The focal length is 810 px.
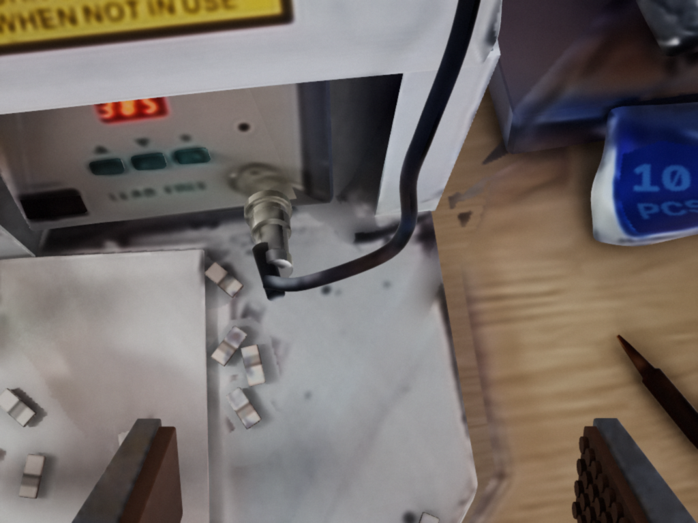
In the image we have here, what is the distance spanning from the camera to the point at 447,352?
1.059 ft

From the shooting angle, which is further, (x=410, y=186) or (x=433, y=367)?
(x=433, y=367)

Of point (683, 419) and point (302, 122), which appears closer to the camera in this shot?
point (302, 122)

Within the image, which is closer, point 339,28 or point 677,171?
point 339,28

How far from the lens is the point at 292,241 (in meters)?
0.333

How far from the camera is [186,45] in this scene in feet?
0.625

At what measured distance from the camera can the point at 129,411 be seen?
0.310 metres

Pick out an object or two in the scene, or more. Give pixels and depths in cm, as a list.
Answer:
- loose connector (31, 468): 30.0 cm
- stray connector (246, 412): 31.1 cm
- dark pen (682, 415): 32.7 cm

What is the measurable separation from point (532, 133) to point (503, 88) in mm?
23

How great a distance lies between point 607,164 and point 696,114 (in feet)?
0.129

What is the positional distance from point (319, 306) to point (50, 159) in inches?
4.52

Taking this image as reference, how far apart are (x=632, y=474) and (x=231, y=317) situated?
211mm

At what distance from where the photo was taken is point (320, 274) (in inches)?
10.63

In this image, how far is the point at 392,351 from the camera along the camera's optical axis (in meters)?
0.322

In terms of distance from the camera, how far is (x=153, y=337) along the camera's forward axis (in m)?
0.317

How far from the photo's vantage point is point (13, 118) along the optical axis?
26.6cm

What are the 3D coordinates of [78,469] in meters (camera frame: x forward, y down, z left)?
(0.303, 0.077, 0.101)

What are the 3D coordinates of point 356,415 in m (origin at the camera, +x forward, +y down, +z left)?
(0.315, 0.060, -0.003)
